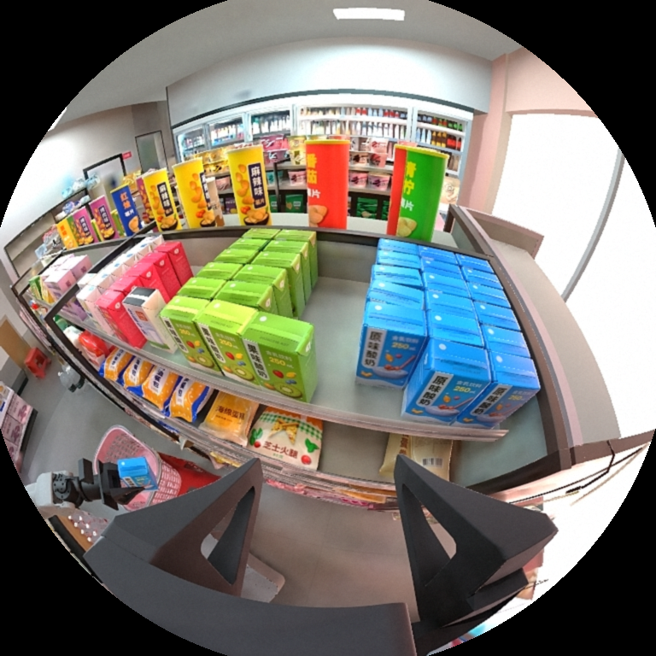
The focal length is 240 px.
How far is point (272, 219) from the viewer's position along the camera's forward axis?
642 mm

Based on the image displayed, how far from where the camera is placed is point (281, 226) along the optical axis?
41.5cm

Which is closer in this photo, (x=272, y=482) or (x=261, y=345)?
(x=261, y=345)

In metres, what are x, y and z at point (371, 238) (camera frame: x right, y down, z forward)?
(0.076, -0.153, 0.382)

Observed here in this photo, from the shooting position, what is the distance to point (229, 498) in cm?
6.1

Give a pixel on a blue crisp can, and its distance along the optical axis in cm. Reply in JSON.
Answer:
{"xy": [128, 204], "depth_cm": 49.8}

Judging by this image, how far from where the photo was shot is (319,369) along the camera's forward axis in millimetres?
316

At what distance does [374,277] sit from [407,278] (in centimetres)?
4.3

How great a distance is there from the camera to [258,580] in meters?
0.63

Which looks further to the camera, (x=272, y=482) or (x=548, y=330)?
(x=272, y=482)

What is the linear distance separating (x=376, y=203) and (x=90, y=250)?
5.350 ft

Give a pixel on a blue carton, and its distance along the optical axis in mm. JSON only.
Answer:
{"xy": [384, 362], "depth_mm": 254}

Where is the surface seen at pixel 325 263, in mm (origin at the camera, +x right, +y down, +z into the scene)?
(-6, -124, 442)

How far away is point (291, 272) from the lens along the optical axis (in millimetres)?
308

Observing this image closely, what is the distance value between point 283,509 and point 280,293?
1396 millimetres

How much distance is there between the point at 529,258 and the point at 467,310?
0.60 meters

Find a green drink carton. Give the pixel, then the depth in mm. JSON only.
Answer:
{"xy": [197, 349], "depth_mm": 265}

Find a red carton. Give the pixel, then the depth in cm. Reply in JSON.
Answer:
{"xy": [159, 258], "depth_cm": 34.8}

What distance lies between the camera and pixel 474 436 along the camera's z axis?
235 mm

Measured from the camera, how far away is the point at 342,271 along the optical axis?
0.45m

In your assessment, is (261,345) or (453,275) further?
(453,275)
